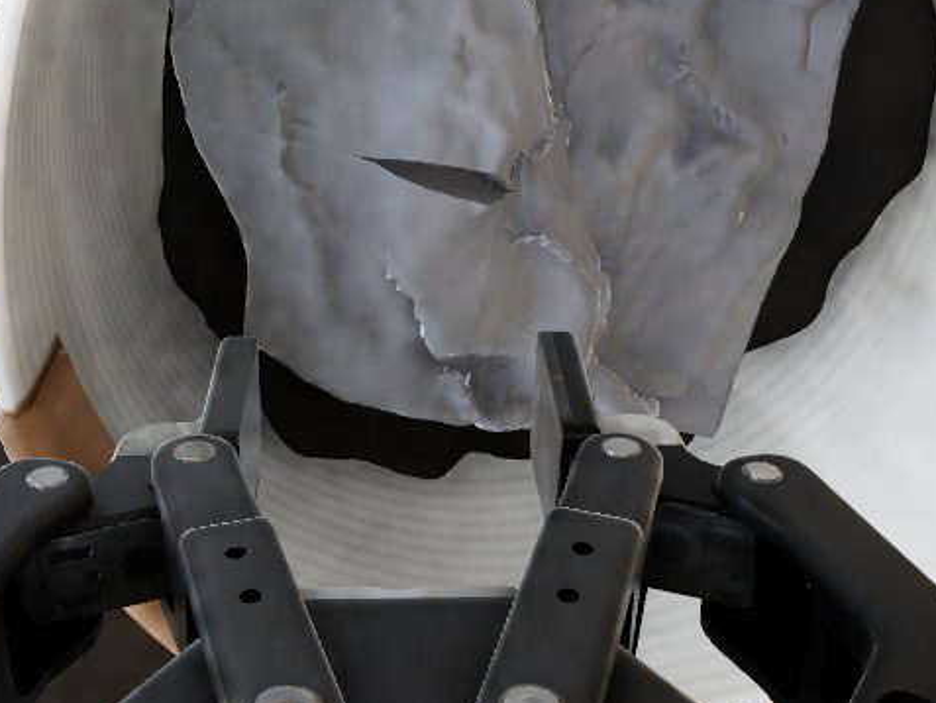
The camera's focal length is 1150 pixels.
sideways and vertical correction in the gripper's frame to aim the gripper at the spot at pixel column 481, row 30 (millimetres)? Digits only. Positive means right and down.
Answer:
(28, -32)
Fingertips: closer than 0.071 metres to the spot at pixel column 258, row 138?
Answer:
No
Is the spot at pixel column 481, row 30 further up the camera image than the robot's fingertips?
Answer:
Yes
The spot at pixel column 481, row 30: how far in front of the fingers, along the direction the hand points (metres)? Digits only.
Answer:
0.164
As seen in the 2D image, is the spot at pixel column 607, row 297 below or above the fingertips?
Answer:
Above
